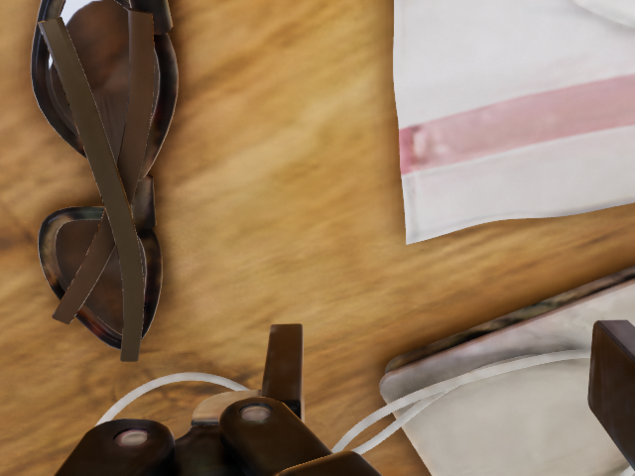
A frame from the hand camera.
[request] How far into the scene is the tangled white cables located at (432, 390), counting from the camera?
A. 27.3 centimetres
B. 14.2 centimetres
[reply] A
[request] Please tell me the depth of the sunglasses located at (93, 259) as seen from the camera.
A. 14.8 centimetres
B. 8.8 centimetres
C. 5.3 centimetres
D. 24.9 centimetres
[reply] D
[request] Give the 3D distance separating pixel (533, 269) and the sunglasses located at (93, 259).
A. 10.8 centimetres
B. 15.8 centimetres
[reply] B
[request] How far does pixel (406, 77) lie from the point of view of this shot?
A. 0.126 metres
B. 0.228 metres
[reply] B
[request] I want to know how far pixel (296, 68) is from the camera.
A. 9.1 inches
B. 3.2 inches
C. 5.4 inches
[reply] A
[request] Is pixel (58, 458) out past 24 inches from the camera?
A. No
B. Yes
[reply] A
